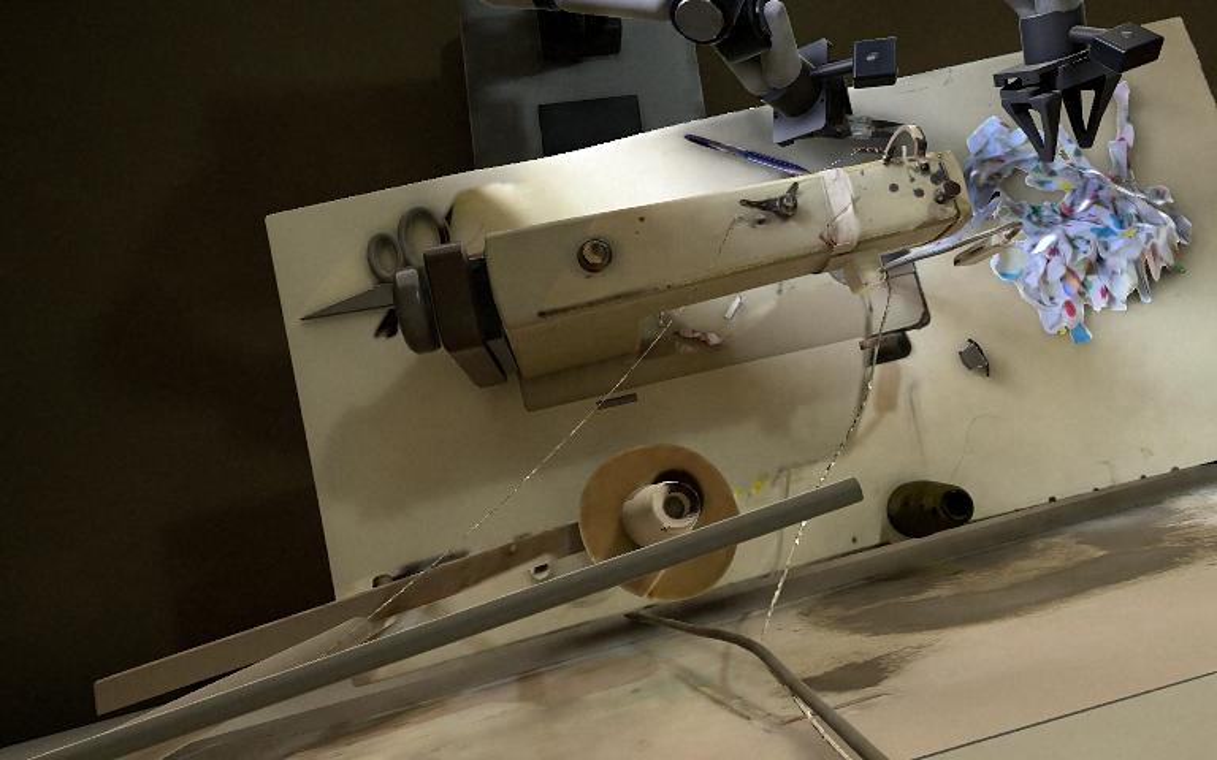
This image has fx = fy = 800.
**How much is the width of the olive green thread cone at pixel 918,513, in mm?**
54 millimeters

**The dark grey shears at pixel 381,296 and the cream sewing machine at pixel 544,279: distance, in mm?**
292 millimeters

